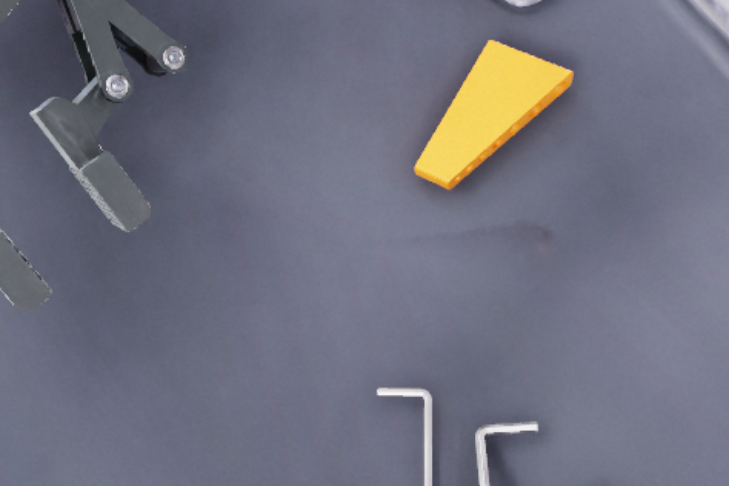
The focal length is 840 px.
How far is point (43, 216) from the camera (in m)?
0.310
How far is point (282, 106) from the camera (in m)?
0.315
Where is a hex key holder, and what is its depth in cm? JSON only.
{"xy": [483, 103], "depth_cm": 29.2}
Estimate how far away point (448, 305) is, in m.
0.274
